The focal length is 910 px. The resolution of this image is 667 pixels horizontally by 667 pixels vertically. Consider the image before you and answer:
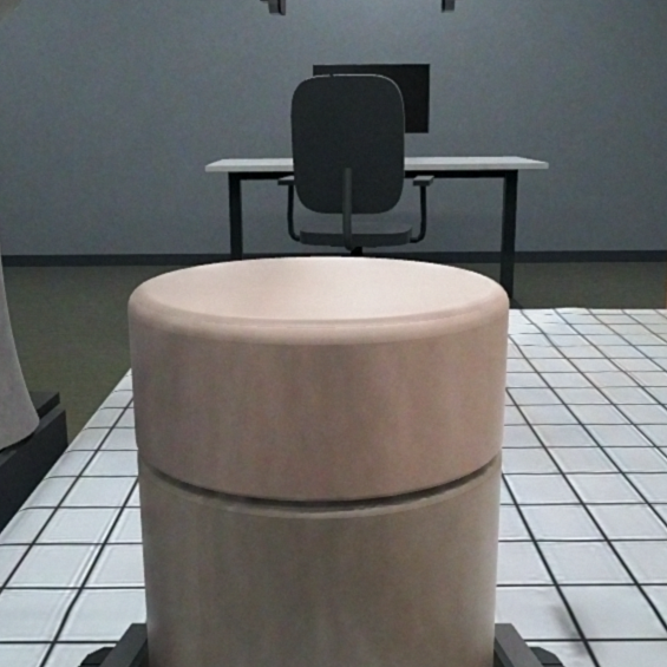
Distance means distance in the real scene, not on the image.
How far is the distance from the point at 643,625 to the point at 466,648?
292 millimetres

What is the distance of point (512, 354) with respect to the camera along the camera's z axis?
869 mm

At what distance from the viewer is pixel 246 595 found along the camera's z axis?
13.5 centimetres

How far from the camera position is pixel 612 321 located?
1010mm

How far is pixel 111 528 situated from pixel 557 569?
240 millimetres

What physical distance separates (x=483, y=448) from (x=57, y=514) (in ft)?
1.407

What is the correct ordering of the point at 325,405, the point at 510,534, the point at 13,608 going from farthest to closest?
the point at 510,534
the point at 13,608
the point at 325,405

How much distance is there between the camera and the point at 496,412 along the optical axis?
14.5 centimetres

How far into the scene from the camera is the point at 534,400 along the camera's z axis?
72.8 cm

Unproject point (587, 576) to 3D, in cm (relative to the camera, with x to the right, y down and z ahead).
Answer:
(12.4, 11.9, 44.7)

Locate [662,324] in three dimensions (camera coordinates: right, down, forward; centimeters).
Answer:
(35.9, -1.0, 99.7)

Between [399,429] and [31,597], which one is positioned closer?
[399,429]

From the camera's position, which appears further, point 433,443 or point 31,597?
point 31,597

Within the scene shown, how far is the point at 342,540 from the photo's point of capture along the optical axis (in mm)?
131

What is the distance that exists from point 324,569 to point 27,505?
0.444 meters

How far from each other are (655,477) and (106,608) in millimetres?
344

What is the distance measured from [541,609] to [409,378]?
1.054 ft

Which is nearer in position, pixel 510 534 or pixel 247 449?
pixel 247 449

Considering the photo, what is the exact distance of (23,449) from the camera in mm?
637

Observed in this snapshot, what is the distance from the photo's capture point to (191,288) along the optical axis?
0.149m

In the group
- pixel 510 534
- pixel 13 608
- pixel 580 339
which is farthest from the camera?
pixel 580 339

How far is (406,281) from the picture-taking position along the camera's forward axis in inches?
6.09

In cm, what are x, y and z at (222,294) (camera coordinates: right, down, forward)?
(-1.8, -0.6, 14.4)
